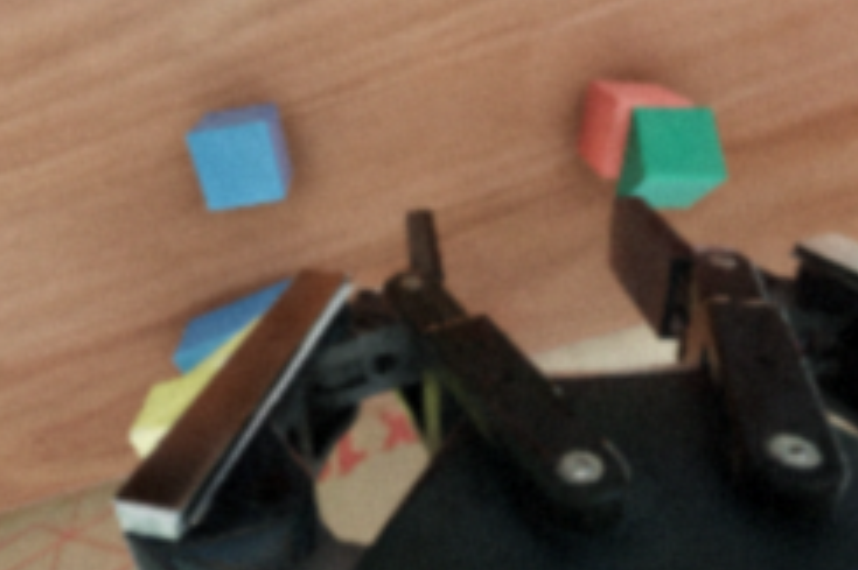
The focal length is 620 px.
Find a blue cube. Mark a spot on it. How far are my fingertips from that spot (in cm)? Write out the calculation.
Where the fingertips would meet: pixel (520, 231), depth ≈ 17.2 cm
Blue cube: pixel (229, 148), depth ≈ 21.9 cm
Ahead = object depth - fingertip depth = 21.9 - 17.2 = 4.7 cm
Right of the fingertips ≈ -9.4 cm
Down from the fingertips ≈ -2.9 cm
Total distance = sqrt(ahead^2 + right^2 + down^2) = sqrt(4.7^2 + (-9.4)^2 + (-2.9)^2) = 10.9 cm
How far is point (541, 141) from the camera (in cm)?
25.6
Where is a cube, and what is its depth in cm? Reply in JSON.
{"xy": [593, 145], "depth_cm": 24.0}
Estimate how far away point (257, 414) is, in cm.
8.8
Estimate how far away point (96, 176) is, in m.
0.25
